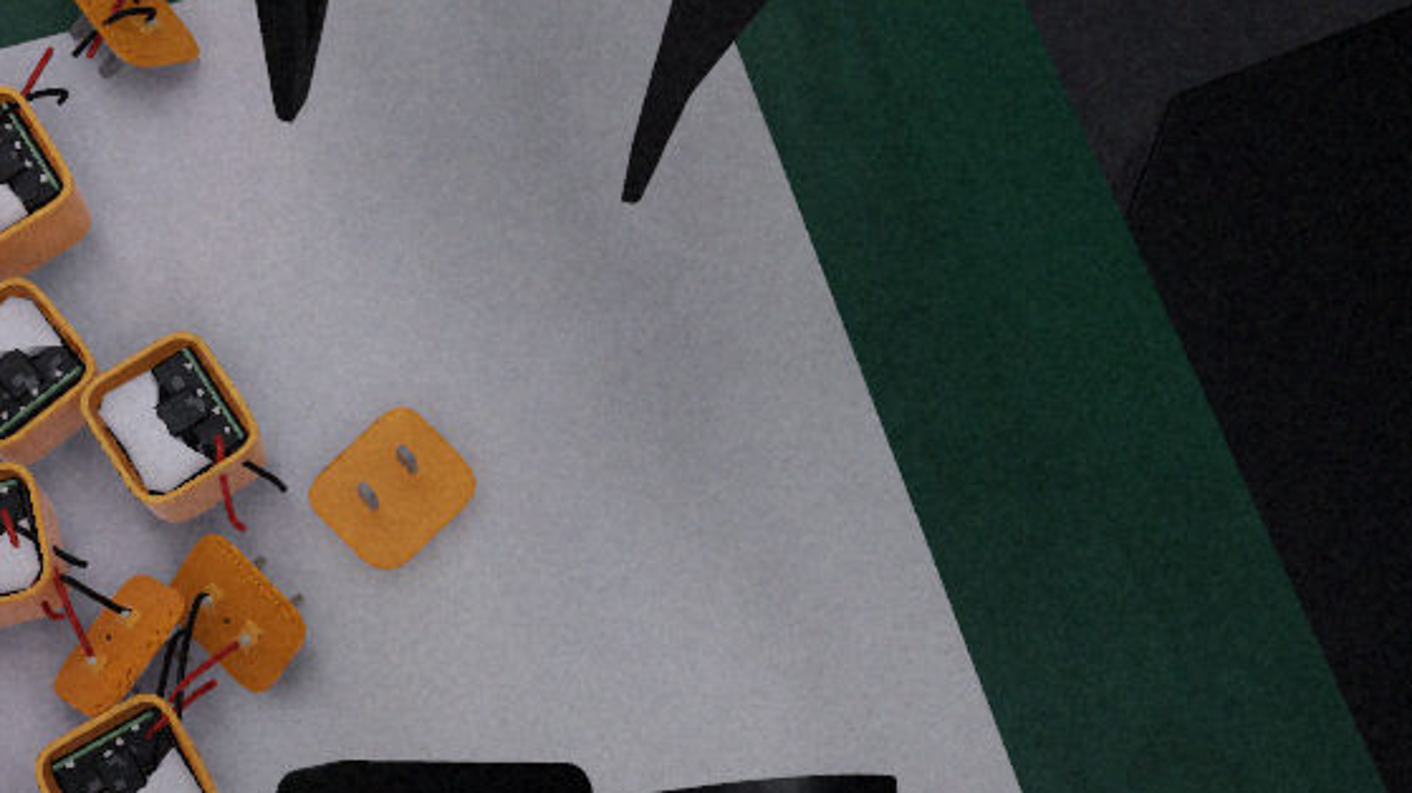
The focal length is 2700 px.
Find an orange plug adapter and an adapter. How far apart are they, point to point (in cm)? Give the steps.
Orange plug adapter: at (210, 428), depth ~ 61.5 cm
Adapter: at (16, 152), depth ~ 62.6 cm
Offset in the image plane ~ 7.9 cm
Depth offset = 62.6 - 61.5 = 1.1 cm
Distance = sqrt(offset in the image plane**2 + depth offset**2) = sqrt(7.9**2 + 1.1**2) = 8.0 cm
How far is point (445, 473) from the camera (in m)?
0.643
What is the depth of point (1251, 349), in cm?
119.5
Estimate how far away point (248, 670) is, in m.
0.625
